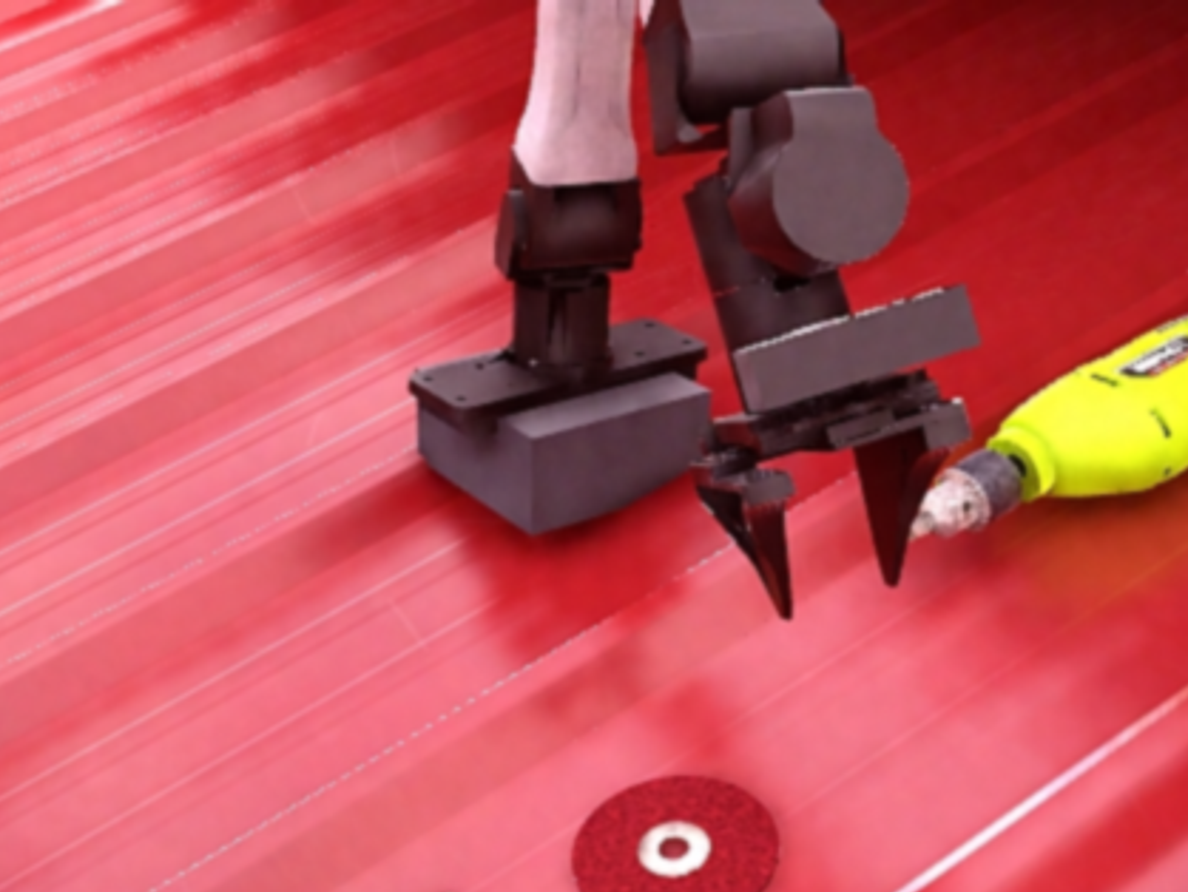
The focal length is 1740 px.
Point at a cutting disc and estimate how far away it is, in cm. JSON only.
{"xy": [717, 833], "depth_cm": 87.1}
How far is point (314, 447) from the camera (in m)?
1.291
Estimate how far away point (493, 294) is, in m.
1.427
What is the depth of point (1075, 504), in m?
1.023
